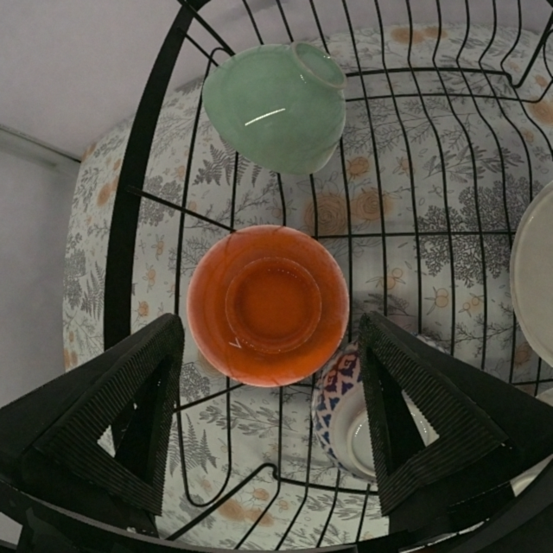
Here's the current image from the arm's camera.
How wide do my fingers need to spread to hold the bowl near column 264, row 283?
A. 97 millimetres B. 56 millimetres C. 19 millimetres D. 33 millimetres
A. 97 millimetres
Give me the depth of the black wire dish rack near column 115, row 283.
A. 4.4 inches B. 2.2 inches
A. 4.4 inches
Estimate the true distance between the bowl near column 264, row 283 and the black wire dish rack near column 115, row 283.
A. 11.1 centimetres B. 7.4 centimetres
B. 7.4 centimetres
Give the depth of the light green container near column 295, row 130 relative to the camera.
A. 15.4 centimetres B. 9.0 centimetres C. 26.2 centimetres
A. 15.4 centimetres
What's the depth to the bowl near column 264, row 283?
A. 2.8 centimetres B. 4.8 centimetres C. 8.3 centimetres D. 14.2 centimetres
D. 14.2 centimetres
